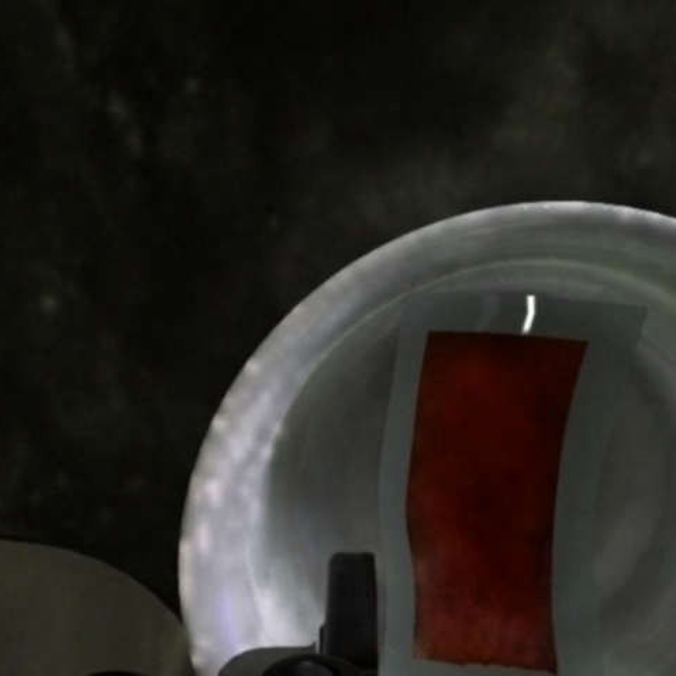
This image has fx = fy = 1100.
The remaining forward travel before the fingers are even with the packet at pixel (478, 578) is 1.9 inches.
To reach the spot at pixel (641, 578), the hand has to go right.
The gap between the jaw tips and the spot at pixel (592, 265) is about 2.3 inches.
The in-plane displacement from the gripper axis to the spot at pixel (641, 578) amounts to 1.2 inches to the right and 0.7 inches down.
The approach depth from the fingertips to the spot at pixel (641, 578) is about 2.2 inches.
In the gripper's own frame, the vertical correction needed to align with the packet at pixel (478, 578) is 0.6 inches down.
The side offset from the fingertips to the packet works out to 0.1 inches to the left.
